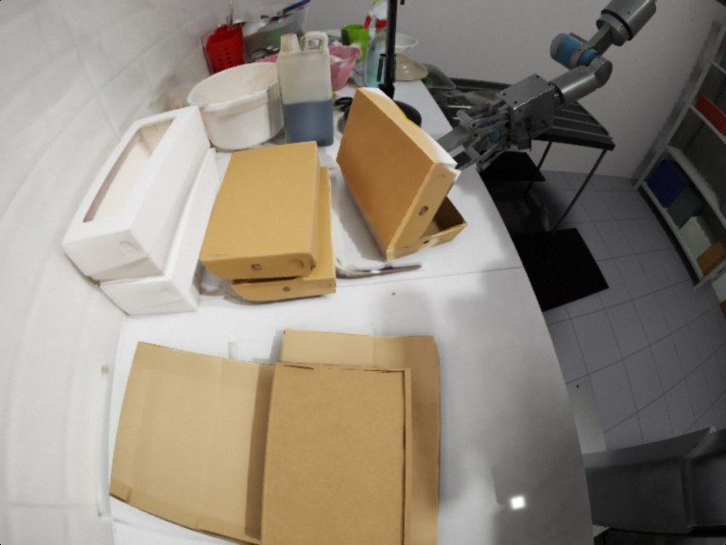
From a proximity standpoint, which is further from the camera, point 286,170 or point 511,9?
point 511,9

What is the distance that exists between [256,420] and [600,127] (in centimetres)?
153.0

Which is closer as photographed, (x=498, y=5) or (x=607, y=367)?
(x=498, y=5)

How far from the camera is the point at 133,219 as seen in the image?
0.243m

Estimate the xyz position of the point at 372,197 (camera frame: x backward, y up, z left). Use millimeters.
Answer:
(-379, 93, -12)

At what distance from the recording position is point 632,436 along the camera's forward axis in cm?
95.1

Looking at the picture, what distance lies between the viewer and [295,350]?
318mm

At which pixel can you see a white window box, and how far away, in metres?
[130,182], 0.369 metres

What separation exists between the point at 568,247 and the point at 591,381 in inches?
30.53

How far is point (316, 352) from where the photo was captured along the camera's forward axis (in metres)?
0.318

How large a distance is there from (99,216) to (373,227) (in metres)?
0.374

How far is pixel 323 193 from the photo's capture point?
40.7cm

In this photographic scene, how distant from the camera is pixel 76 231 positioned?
24.1 centimetres

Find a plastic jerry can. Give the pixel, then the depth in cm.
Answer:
(302, 122), 50.2 cm

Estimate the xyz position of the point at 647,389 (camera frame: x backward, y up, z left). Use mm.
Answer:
(-1066, -609, -1481)

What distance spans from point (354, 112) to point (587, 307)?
5.138 feet

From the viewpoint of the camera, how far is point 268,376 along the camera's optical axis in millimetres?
302

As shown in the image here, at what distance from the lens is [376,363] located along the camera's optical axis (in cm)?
31.4

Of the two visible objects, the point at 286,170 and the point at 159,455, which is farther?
the point at 286,170
